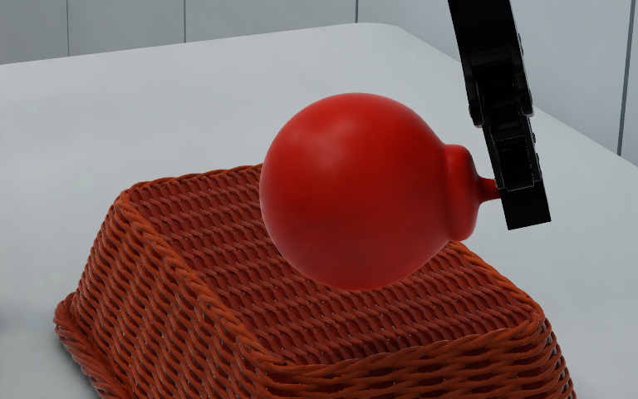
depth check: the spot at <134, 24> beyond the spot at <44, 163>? Yes.
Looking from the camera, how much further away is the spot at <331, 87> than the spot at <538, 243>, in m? 0.27
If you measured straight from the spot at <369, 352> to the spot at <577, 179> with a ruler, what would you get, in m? 0.48
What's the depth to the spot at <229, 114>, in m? 1.36
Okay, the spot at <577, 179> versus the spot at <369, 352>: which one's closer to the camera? spot at <369, 352>
